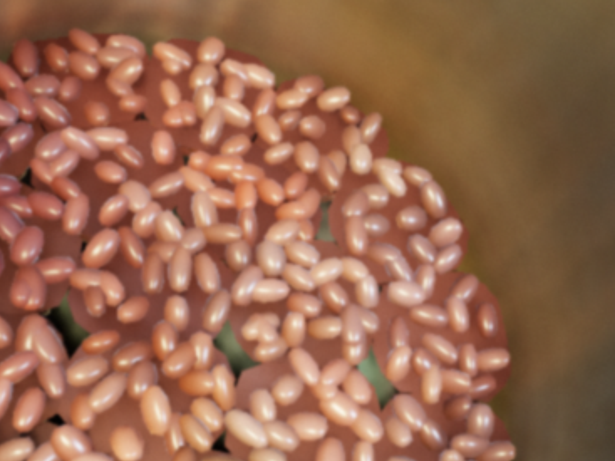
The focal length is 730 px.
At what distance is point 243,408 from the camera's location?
18.1 cm

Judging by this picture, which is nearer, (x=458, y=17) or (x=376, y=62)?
(x=458, y=17)

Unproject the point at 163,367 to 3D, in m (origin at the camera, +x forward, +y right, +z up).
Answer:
(0.176, -0.035, -0.033)

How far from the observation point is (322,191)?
0.216 meters

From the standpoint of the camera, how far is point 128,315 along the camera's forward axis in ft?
0.586

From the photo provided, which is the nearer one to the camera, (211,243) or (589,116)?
(589,116)

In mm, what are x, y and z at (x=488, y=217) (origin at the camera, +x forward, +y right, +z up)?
(209, 51, 4)

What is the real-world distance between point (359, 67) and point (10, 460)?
14.2 cm

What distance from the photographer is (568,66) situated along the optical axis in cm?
16.8

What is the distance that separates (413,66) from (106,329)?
0.109m

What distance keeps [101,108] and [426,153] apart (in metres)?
0.095

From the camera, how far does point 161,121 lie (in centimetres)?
21.6

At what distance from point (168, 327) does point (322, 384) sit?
41 millimetres

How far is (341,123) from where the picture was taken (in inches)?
9.01

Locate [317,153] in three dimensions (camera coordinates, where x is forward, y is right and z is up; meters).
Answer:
(0.216, 0.003, 0.022)

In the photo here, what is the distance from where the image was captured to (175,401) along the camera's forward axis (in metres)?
0.178

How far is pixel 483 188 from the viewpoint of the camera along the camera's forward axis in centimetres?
20.8

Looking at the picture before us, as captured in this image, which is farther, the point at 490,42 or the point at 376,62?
the point at 376,62

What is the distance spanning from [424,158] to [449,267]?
3.6 centimetres

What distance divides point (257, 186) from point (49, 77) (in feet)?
0.216

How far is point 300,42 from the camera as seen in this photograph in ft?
0.735

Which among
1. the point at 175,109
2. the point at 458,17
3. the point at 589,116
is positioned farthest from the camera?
the point at 175,109

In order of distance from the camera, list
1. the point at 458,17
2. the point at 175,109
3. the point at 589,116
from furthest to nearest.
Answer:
the point at 175,109 → the point at 458,17 → the point at 589,116
